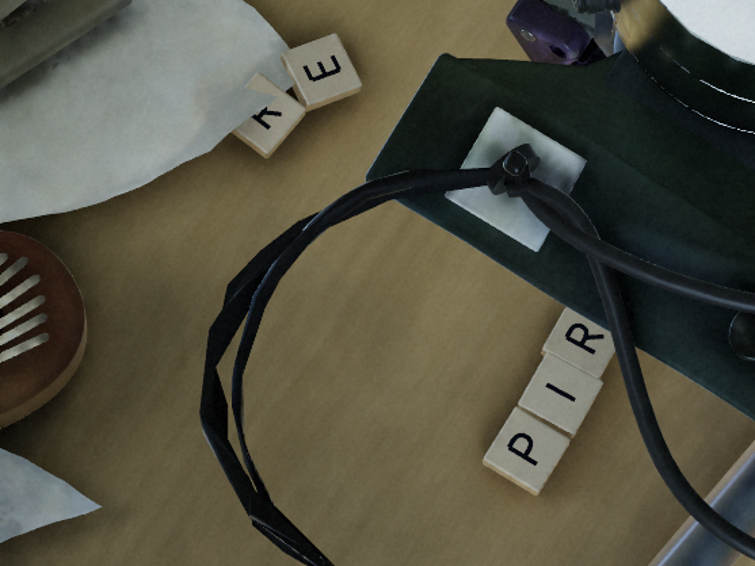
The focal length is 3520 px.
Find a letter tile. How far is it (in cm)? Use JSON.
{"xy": [521, 461], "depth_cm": 102.9}
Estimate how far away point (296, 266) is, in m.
1.05
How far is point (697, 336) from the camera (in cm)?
86.2
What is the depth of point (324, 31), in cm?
108.0
